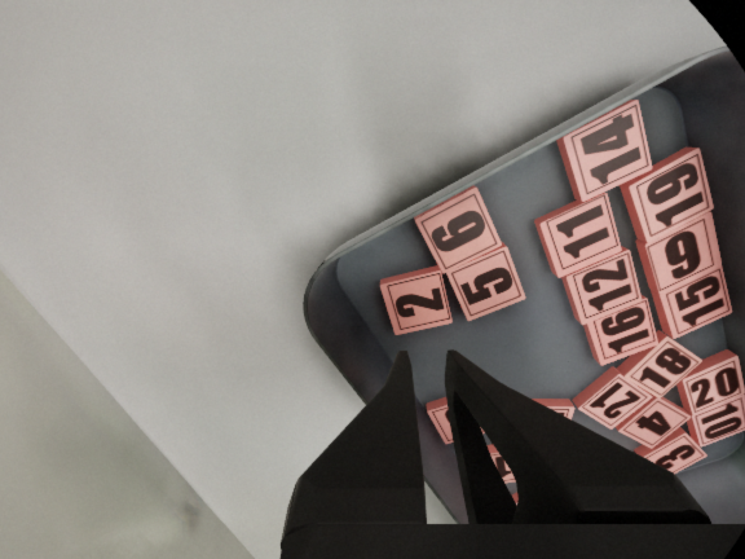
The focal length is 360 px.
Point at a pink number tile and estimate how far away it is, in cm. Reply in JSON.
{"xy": [422, 291], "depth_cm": 17.4}
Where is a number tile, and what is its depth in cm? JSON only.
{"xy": [485, 295], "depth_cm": 17.4}
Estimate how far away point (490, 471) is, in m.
0.102
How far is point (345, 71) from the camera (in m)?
0.146
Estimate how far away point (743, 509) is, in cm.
21.5
